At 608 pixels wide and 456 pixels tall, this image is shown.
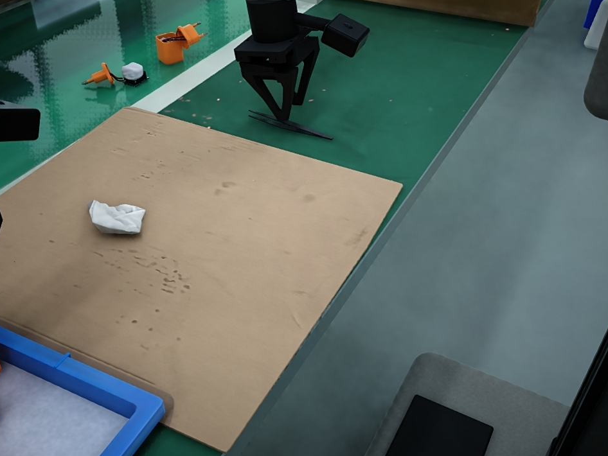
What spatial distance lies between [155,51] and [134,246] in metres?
0.475

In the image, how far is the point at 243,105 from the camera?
34.52 inches

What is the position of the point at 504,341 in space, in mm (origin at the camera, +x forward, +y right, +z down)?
(1583, 485, 275)

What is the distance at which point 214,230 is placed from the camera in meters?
0.665

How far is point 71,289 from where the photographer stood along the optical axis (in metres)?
0.595

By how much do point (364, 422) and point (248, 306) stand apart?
90.1 centimetres

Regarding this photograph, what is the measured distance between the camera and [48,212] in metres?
0.682

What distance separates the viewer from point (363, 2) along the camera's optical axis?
1.180 m

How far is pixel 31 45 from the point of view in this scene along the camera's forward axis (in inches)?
40.24

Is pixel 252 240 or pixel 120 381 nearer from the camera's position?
pixel 120 381

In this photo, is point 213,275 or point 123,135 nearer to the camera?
point 213,275

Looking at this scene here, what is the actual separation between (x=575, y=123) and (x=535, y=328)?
1.099 metres

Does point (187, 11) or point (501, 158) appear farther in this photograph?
point (501, 158)

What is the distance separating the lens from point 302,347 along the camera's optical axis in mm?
556

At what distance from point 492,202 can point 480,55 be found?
106.7 centimetres

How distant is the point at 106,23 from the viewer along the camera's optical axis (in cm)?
109.5

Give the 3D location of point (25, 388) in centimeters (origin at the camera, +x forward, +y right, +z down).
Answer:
(50.9, -21.7, 12.5)
